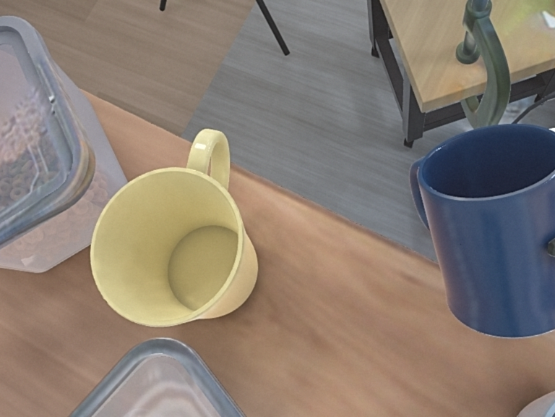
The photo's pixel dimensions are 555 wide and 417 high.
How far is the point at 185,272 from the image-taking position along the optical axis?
475 millimetres

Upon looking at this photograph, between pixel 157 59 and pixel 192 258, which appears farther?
pixel 157 59

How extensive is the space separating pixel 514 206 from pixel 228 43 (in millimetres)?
1458

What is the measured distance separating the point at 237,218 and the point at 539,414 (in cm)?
22.0

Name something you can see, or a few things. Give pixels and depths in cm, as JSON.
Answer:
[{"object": "yellow mug", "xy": [178, 231], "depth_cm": 47.2}, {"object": "dark blue mug", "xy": [478, 211], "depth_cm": 28.2}]

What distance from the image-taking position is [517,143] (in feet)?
1.089

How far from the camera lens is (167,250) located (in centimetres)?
47.4

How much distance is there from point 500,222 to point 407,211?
1.128 meters

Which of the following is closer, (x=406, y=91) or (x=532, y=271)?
(x=532, y=271)

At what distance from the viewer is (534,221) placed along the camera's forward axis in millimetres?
281

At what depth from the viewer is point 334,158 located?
1.467 meters

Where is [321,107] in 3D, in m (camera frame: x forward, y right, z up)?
(1.514, 0.120, 0.272)

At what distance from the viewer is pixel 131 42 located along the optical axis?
1698 mm

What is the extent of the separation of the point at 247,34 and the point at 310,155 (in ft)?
1.395

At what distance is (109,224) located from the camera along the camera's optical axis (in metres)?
0.401

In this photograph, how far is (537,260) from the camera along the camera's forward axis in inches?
11.53

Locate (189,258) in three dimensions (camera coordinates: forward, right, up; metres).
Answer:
(0.478, -0.074, -0.043)

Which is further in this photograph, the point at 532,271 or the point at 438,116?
the point at 438,116
